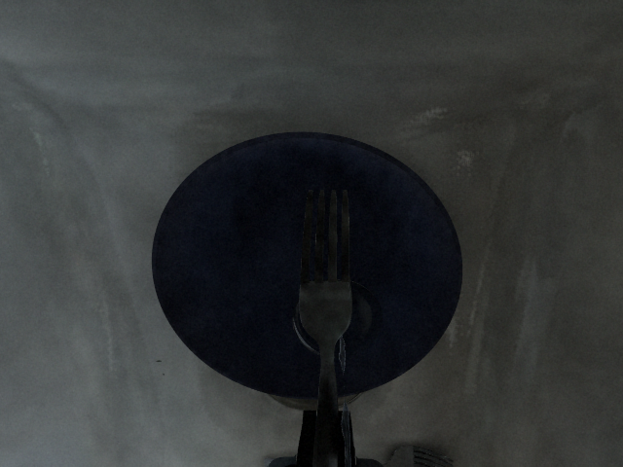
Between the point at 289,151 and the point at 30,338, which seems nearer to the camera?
the point at 289,151

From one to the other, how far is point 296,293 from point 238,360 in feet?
0.210

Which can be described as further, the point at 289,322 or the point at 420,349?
the point at 289,322

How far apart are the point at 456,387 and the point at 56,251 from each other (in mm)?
340

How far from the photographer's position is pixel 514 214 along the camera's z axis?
0.643 feet

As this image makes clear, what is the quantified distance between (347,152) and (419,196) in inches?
1.85

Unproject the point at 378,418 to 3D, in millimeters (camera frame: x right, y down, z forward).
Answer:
(67, 180, 271)

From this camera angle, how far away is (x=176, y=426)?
0.287m

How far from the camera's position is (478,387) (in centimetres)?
24.6

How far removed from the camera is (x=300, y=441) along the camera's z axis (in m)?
0.123

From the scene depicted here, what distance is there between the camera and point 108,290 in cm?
24.1

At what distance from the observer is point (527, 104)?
0.560 feet

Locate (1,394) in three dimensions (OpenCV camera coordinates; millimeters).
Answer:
(-188, 99, 191)

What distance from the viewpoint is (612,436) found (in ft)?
0.502

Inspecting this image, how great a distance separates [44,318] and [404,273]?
255 millimetres

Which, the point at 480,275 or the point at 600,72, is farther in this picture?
the point at 480,275

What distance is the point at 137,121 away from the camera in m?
0.201

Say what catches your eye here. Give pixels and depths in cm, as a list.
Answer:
- large fork [324,300]: 14.5 cm
